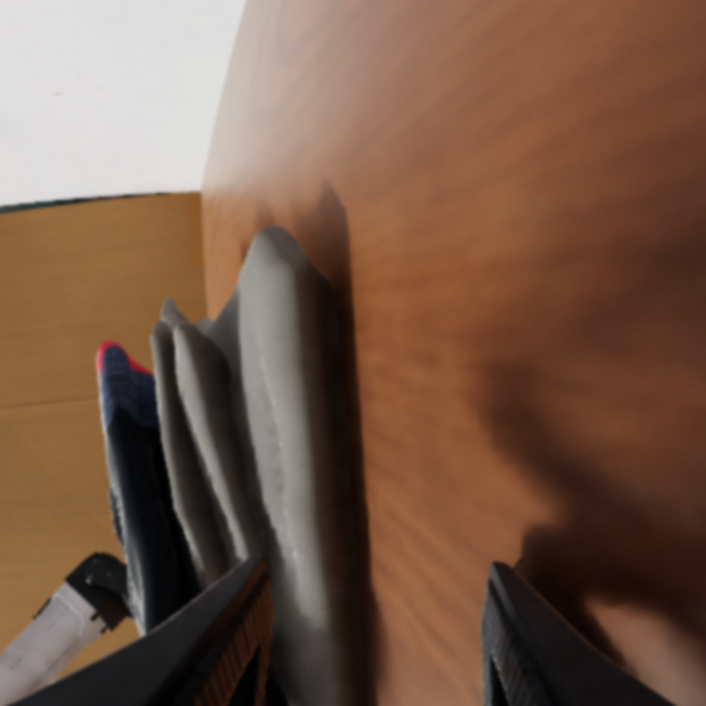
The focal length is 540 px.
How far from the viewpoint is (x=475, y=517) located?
0.108 m

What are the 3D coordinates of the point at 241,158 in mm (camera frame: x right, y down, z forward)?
(-83, -143, 378)

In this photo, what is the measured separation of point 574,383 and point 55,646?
601mm

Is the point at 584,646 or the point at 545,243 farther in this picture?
the point at 545,243

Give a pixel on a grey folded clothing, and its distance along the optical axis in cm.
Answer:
(211,388), 19.2 cm

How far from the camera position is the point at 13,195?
0.700m

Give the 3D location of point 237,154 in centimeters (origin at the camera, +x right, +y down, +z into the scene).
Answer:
(-9.0, -15.3, 39.5)

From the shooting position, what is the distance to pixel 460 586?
116 mm

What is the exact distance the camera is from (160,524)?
0.211 m

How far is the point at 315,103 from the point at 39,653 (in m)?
0.578

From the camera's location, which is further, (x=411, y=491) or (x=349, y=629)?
(x=349, y=629)

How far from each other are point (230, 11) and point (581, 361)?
0.408 meters

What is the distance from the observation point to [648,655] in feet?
0.202

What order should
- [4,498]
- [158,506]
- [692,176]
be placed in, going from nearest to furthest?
[692,176] < [158,506] < [4,498]

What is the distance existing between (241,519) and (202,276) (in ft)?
2.299

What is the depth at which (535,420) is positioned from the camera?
0.087 m

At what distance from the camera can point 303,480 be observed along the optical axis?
169 millimetres

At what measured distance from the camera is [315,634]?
0.582ft
